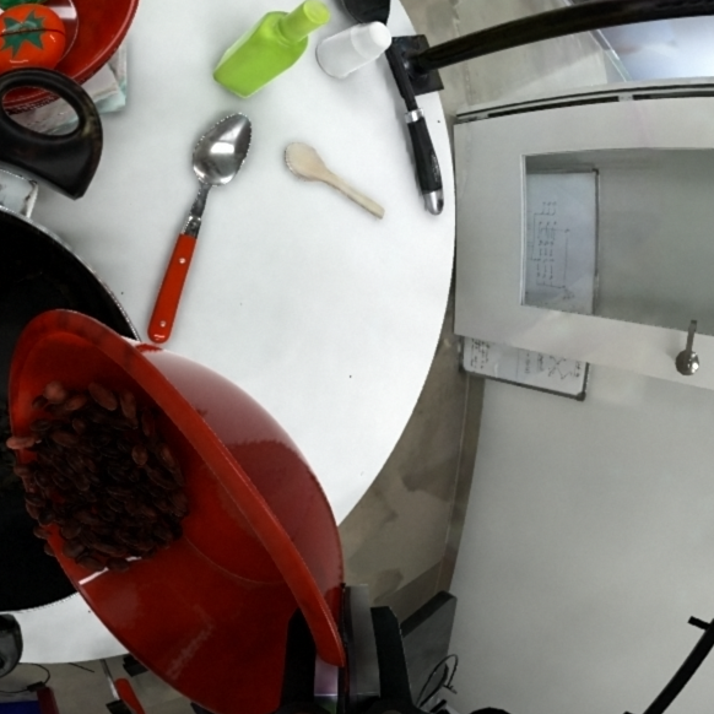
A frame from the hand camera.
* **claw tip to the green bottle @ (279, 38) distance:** 0.303 meters.
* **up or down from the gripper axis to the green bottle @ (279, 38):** Up.
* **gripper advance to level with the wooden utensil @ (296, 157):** 0.291 meters.
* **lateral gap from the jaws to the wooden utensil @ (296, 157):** 0.034 meters to the left.
